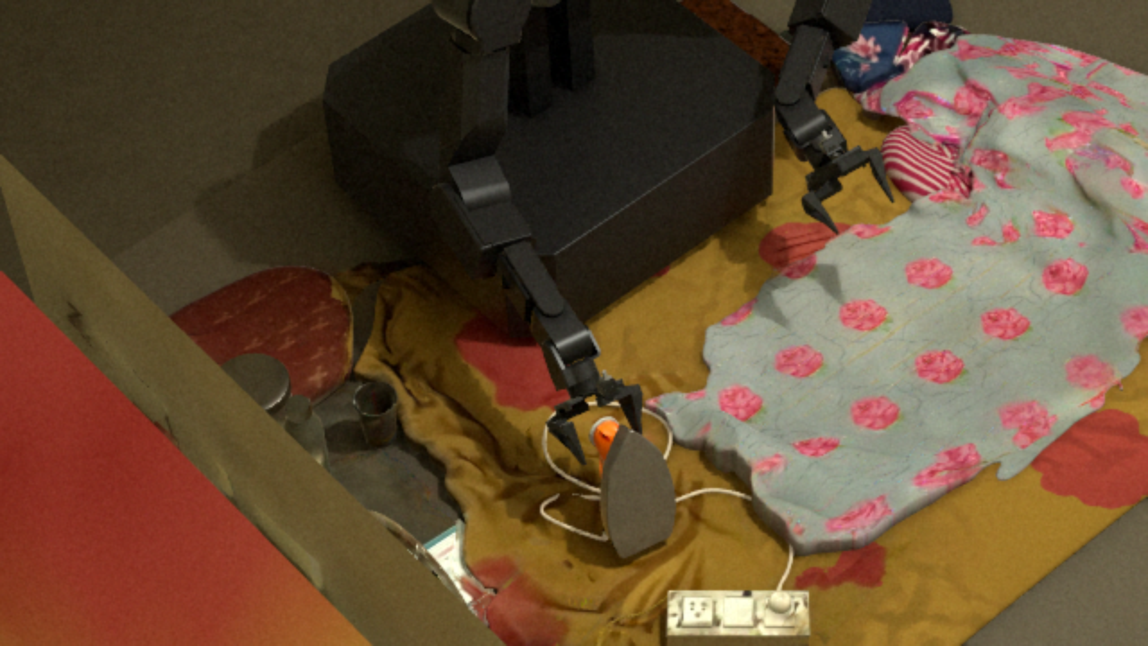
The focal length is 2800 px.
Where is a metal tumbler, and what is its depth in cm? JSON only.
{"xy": [373, 415], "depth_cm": 451.3}
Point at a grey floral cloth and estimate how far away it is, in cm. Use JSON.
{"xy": [838, 393], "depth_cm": 461.2}
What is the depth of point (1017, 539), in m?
4.41
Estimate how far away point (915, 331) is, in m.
4.69
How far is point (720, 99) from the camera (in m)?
4.74
